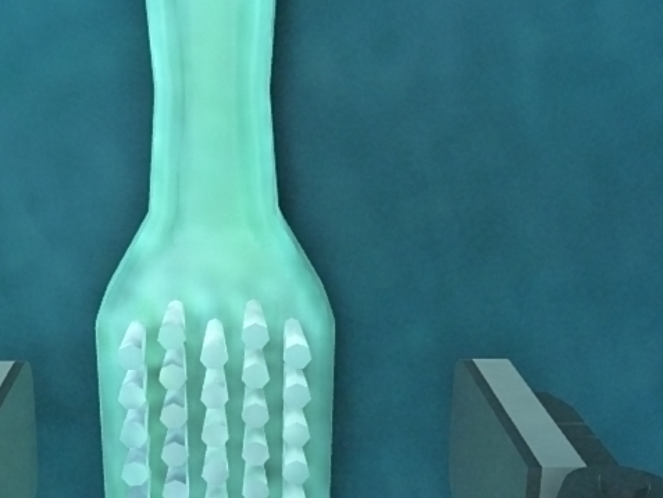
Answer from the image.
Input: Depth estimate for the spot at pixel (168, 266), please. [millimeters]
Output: About 154 mm
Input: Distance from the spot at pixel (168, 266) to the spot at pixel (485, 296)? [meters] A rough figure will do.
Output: About 0.05 m
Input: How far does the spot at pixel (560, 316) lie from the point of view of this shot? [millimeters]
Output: About 171 mm
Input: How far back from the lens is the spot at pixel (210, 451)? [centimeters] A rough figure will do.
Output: About 15 cm
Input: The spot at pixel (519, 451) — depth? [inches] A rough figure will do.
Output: About 5 in
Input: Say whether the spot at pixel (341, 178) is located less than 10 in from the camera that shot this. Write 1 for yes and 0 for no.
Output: 1
